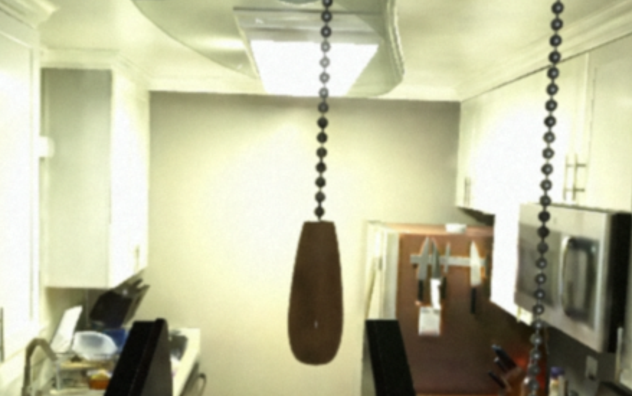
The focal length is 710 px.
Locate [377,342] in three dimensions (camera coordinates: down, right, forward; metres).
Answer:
(0.028, 0.012, 0.139)

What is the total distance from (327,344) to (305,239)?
0.100ft

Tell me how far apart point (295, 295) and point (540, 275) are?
67 mm

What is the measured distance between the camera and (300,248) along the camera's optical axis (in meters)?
0.202

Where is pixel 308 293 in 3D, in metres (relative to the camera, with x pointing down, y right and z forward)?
(0.027, -0.002, 0.199)

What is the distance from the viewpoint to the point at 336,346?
7.96 inches

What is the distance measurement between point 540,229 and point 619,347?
6.365ft

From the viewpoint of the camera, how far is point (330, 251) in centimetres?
20.0

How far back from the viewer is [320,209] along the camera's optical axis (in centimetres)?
20.4

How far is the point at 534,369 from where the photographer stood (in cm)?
19.4

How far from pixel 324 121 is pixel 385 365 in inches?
3.50

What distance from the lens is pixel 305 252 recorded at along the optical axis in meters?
0.200

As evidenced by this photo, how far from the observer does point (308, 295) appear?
19.9cm

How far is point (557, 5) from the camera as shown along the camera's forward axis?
0.626ft

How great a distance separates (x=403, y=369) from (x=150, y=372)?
1.85 inches

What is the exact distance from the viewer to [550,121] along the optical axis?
0.192m

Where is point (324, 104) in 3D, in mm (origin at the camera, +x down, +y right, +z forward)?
(-26, 2, 203)
